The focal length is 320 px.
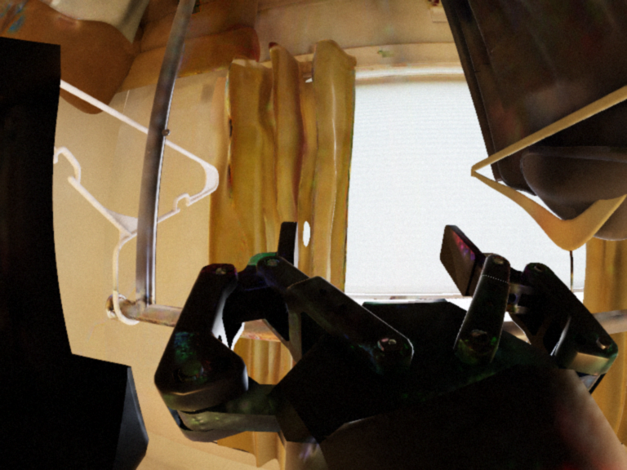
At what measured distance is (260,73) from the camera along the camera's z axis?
1.248m

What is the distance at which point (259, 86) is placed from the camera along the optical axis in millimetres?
1229

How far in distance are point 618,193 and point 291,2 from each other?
73.03 inches

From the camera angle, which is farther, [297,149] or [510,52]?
[297,149]

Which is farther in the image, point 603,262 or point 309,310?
point 603,262

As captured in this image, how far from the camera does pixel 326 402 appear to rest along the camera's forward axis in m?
0.066

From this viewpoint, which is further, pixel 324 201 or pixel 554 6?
pixel 324 201

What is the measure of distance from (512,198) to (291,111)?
0.919 metres

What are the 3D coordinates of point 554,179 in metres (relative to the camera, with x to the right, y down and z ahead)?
(0.210, -0.049, 0.221)

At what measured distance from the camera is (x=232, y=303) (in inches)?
4.39

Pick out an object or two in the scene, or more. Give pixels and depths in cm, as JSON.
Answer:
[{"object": "metal clothes rack", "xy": [153, 170], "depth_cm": 32.6}, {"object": "white plastic hanger", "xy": [124, 223], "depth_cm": 32.0}]

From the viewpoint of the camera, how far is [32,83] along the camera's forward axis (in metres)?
0.013

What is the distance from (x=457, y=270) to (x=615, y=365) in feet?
4.187

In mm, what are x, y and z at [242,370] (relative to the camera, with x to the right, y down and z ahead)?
(-17, 33, 72)

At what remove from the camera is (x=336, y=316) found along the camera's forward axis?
0.273 feet

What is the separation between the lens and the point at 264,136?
1159 millimetres

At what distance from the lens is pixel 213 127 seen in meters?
1.274

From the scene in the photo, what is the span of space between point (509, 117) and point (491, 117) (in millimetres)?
34
